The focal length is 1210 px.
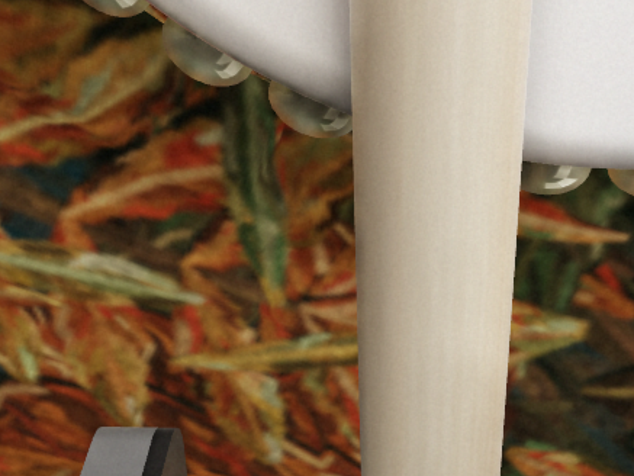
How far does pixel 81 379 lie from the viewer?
281 millimetres

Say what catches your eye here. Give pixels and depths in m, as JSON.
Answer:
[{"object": "wooden drum stick", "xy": [446, 331], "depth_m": 0.114}]

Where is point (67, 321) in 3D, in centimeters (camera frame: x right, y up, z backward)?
(-5.5, -1.8, -27.1)

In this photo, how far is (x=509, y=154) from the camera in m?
0.108

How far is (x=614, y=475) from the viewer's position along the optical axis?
28.9cm

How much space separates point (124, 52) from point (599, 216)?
0.103 m

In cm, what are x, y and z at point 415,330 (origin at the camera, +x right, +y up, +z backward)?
(0.9, -0.9, -11.4)

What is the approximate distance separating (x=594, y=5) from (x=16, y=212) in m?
0.171

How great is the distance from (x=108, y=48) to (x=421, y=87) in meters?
0.149

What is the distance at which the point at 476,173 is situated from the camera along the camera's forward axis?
4.18 inches

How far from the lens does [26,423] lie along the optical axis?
0.288 meters

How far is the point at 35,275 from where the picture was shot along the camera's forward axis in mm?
265

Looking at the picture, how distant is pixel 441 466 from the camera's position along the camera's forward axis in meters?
0.122

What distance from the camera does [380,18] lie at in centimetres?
10.1

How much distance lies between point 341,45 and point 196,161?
0.452ft
